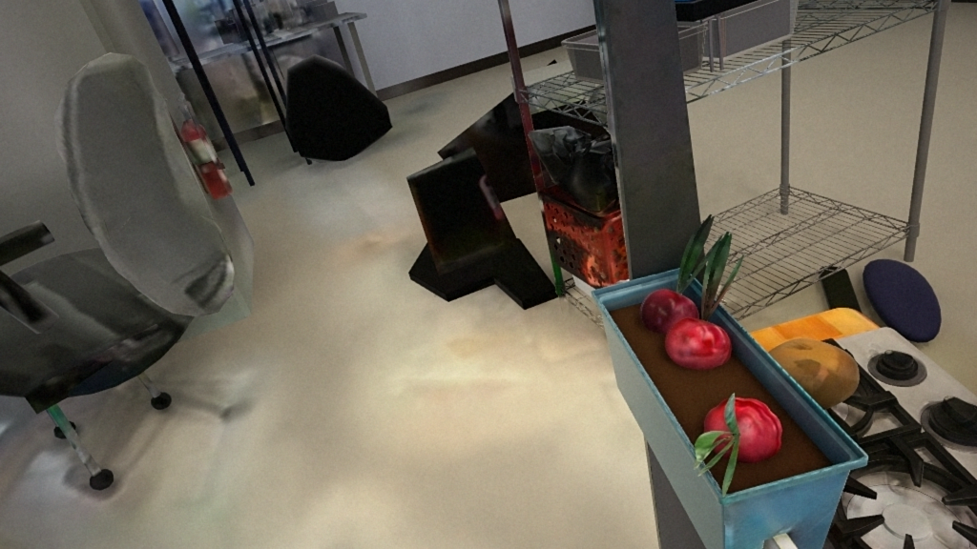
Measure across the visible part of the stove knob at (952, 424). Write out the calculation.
Real size ≈ 4.2 cm
Edge pixels: (952, 396), (952, 442)
Apparent size = 442 - 396 = 46 px
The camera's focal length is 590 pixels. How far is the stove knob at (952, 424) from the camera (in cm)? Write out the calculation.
Depth = focal length · real size / apparent size = 590 · 4.2 / 46 = 53.9 cm
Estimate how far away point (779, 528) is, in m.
0.40
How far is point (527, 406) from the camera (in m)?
1.54
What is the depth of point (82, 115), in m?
1.17
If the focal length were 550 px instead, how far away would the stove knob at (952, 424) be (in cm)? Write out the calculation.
Depth = focal length · real size / apparent size = 550 · 4.2 / 46 = 50.2 cm
